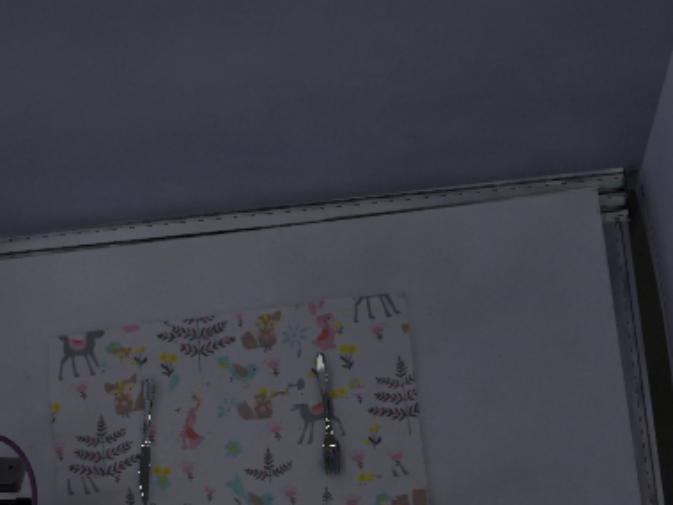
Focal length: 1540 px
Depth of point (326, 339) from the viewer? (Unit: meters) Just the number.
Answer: 2.33
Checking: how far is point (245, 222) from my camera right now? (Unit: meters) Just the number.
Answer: 2.41
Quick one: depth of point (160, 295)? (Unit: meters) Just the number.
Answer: 2.38
